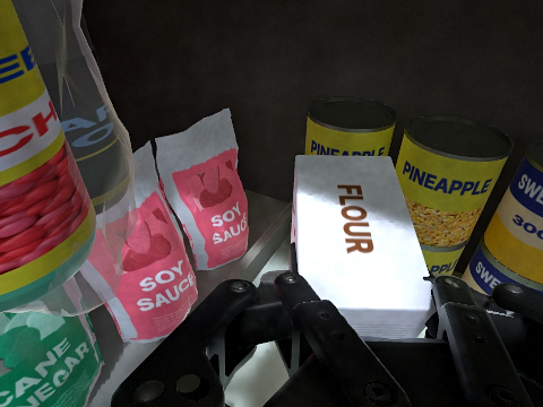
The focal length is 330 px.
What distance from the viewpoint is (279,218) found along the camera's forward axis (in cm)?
35.0

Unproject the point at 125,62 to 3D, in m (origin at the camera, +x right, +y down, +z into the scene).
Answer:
(-0.180, -0.173, 0.408)

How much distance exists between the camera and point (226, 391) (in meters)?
0.238

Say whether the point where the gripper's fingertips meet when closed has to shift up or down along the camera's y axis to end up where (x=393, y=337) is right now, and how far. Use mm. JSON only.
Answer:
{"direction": "down", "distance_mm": 28}

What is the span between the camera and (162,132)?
0.443 meters

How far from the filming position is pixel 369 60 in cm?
27.1

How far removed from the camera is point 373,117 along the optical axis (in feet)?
0.836

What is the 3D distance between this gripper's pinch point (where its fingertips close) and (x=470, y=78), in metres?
0.181

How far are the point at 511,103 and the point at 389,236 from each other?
18.2cm

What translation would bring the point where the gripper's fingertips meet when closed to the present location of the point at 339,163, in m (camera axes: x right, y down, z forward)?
(-0.002, -0.050, 0.006)

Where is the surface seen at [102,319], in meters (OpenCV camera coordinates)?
(-0.136, 0.093, 0.268)

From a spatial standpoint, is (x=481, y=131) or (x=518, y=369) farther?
(x=481, y=131)

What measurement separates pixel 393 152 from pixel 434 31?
0.101m

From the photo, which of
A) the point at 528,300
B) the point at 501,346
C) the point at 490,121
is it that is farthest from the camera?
the point at 490,121

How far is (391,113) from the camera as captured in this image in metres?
0.259

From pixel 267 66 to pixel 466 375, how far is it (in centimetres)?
30.3

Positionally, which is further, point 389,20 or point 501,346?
point 389,20

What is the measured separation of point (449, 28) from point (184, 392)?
0.901ft

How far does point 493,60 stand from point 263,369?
28.1 cm

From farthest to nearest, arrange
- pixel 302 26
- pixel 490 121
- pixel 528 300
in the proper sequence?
pixel 302 26
pixel 490 121
pixel 528 300

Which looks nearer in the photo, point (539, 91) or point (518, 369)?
point (518, 369)

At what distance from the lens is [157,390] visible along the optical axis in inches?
2.82

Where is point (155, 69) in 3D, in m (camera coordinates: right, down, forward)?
(-0.136, -0.158, 0.390)

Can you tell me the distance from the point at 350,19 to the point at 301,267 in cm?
22.2

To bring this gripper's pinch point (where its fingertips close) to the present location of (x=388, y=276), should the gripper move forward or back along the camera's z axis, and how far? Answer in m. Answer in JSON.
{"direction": "back", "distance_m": 0.040}

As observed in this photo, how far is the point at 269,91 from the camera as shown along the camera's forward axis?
33.1cm

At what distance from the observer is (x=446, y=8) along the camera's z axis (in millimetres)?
229
